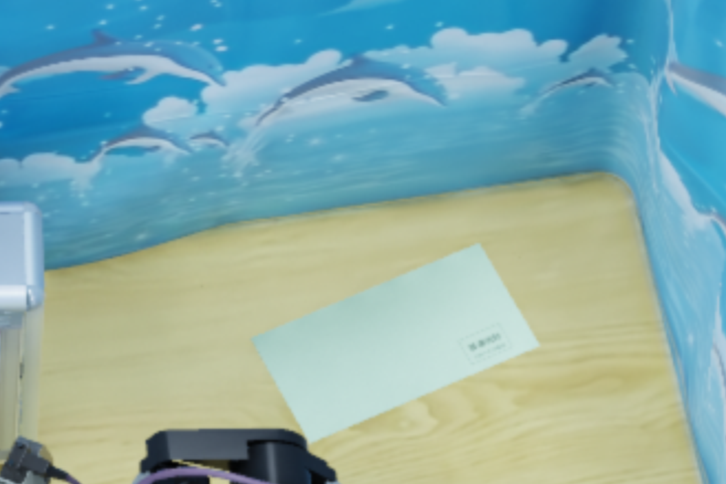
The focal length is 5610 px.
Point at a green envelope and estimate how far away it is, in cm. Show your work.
Pixel: (460, 321)
Edge pixels: (280, 390), (508, 294)
Apparent size = sqrt((508 - 280)^2 + (390 - 294)^2) = 247 px
True size ≈ 21.6 cm
Depth = focal length * true size / apparent size = 5610 * 21.6 / 247 = 490.6 cm
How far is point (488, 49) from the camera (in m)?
4.509
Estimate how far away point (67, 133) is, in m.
4.523
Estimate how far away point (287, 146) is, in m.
4.608
